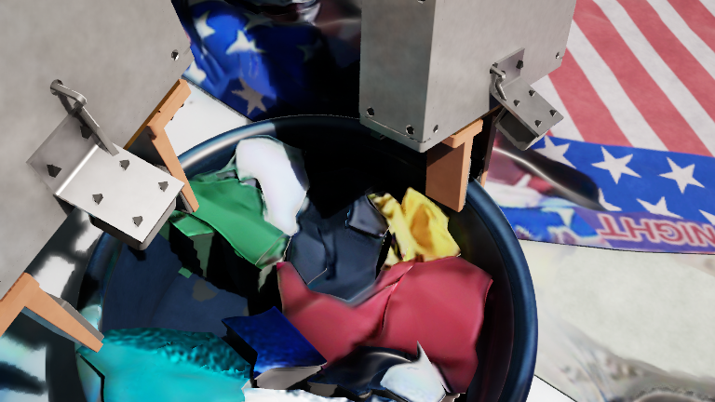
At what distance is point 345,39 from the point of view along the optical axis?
0.568 metres

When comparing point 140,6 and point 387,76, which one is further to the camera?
point 387,76

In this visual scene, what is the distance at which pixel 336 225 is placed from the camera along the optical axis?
1.471 feet

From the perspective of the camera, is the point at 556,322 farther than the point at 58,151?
Yes

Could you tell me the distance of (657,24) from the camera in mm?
639

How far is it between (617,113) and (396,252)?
265 millimetres

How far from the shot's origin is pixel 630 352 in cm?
46.9

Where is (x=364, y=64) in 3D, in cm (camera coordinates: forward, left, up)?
(33.9, -0.4, 6.9)

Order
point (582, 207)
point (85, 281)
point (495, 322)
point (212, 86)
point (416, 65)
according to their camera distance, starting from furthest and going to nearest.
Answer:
point (212, 86)
point (582, 207)
point (495, 322)
point (85, 281)
point (416, 65)

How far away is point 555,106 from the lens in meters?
0.576

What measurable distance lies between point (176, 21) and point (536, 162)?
35.8 centimetres

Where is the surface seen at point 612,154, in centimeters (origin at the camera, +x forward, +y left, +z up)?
(55.5, -21.0, 3.8)

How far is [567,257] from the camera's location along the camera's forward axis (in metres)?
0.505

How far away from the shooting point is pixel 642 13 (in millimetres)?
645

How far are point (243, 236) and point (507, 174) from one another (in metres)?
0.219

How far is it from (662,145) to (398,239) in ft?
0.868

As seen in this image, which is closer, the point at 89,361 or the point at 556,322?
the point at 89,361

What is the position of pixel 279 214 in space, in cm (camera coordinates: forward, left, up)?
(43.6, 5.0, -0.9)

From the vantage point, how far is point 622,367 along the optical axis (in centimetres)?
46.2

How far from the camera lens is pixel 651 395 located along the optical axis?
17.86 inches

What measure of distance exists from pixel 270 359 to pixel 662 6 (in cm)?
53.0

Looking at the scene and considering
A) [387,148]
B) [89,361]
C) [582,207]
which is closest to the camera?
[89,361]

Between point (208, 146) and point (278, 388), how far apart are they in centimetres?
15.6
